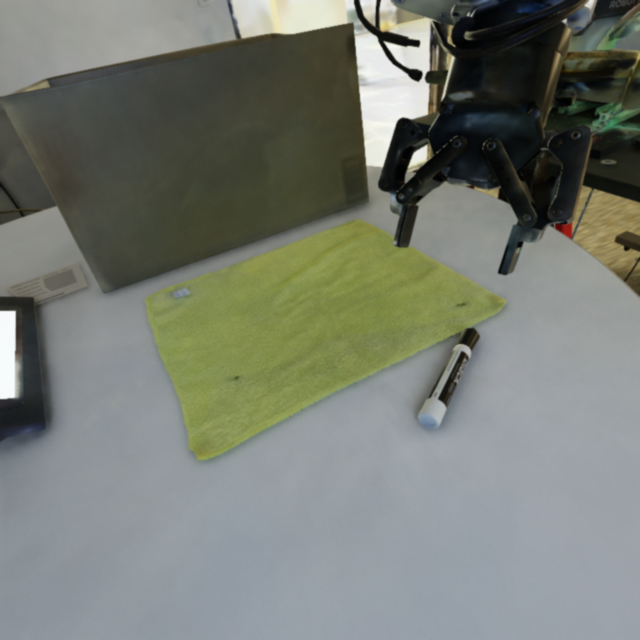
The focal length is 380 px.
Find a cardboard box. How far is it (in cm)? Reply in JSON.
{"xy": [223, 147], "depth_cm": 54.8}
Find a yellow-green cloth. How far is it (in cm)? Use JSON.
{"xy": [393, 299], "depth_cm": 45.9}
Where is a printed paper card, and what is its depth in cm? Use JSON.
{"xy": [66, 281], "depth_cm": 63.7}
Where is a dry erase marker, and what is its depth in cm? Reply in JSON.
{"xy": [432, 421], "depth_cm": 31.6}
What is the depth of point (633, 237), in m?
1.530
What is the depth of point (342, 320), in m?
0.444
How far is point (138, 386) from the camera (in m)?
0.417
